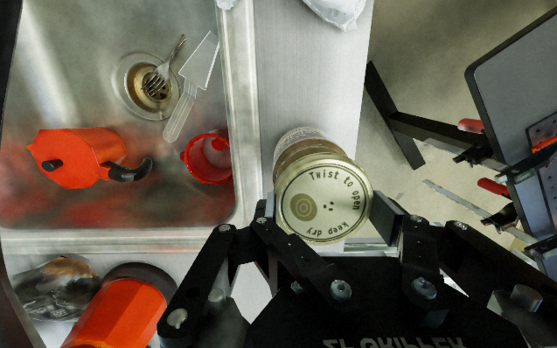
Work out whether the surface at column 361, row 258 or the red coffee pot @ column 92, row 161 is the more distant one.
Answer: The red coffee pot @ column 92, row 161
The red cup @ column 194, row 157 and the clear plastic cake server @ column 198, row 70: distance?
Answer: 15.0 centimeters
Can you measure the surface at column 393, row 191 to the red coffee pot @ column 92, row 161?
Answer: 138.3 centimeters
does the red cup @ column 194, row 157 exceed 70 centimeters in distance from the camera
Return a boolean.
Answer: False
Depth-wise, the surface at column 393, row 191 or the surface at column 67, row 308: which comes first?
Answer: The surface at column 67, row 308
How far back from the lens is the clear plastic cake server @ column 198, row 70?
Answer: 38.6 centimeters
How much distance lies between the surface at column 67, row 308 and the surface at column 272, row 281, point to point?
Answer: 37.2 centimeters
